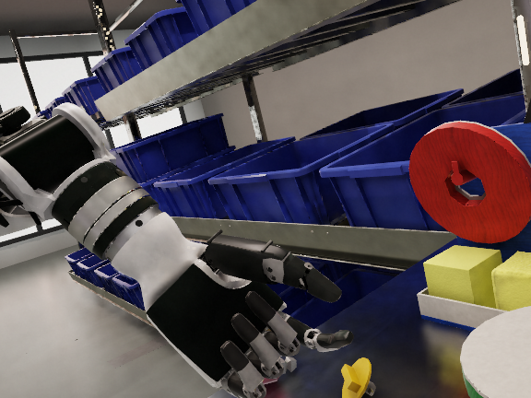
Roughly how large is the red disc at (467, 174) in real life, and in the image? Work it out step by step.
Actual size ≈ 13.7 cm
Endpoints: (426, 133), (522, 229)
Size in pixels = √((522 − 426)² + (229 − 133)²) = 136 px
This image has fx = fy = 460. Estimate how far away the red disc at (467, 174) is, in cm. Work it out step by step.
Distance from the camera = focal length × actual size / size in pixels = 460 × 13.7 / 136 = 46.3 cm
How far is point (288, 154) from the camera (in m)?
1.604
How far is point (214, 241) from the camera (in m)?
0.325
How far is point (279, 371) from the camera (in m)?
0.320
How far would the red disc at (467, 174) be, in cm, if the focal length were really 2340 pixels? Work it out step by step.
Distance from the camera = focal length × actual size / size in pixels = 2340 × 13.7 / 136 = 235.7 cm
